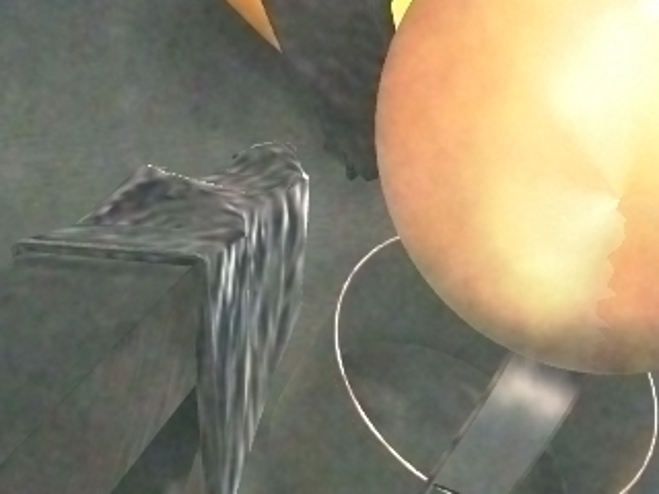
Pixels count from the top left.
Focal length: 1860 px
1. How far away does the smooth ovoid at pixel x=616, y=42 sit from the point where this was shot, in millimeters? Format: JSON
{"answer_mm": 141}
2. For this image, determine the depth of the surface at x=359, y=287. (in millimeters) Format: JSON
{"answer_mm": 311}
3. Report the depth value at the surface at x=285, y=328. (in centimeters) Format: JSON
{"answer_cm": 14.7}
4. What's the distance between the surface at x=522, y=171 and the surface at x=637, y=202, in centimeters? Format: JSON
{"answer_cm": 0.9}
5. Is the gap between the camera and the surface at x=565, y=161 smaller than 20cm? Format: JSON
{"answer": true}
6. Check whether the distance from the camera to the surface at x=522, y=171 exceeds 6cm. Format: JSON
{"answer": true}
